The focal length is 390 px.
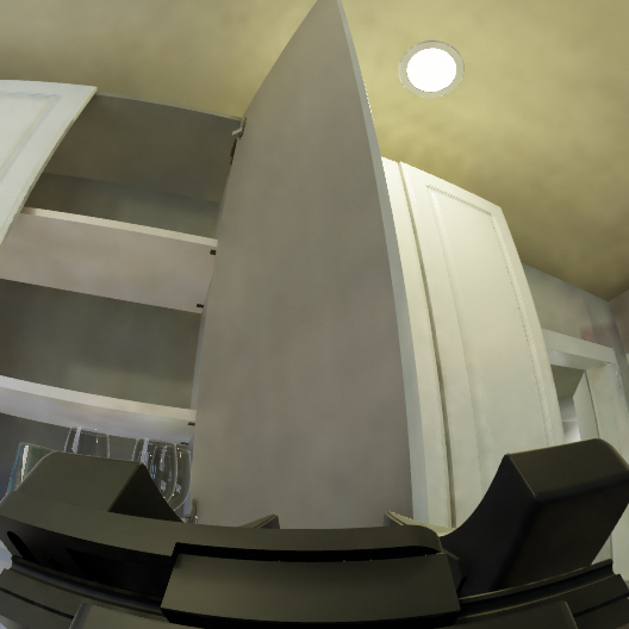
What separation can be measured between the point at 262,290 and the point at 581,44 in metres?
1.061

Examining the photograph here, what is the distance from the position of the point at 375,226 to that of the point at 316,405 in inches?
4.61

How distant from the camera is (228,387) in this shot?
39.6 centimetres

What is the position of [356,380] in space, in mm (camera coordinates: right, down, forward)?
(23, 36, 210)

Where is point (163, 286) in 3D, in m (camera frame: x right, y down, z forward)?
(-0.314, -0.059, 0.766)

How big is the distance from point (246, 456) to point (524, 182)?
1277 millimetres

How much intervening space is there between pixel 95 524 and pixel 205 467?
0.410 metres

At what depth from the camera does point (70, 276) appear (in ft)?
2.355

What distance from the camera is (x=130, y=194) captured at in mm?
942

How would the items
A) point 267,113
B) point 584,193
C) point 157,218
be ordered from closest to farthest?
point 267,113 → point 157,218 → point 584,193

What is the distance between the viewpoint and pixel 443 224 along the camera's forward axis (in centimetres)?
87.2

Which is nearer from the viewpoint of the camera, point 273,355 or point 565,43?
point 273,355

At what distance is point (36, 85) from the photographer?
61.6cm

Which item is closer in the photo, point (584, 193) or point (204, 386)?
point (204, 386)

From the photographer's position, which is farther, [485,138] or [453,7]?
[485,138]

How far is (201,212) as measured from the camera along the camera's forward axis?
1004mm

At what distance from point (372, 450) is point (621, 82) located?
1.268 m

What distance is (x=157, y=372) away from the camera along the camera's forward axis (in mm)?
772

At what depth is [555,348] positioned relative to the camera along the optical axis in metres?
1.354

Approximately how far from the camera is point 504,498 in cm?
4.6

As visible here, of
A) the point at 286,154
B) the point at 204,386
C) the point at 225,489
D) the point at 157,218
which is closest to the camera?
the point at 225,489

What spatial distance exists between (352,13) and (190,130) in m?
0.471

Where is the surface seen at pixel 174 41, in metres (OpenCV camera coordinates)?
(-0.334, -0.662, 0.732)
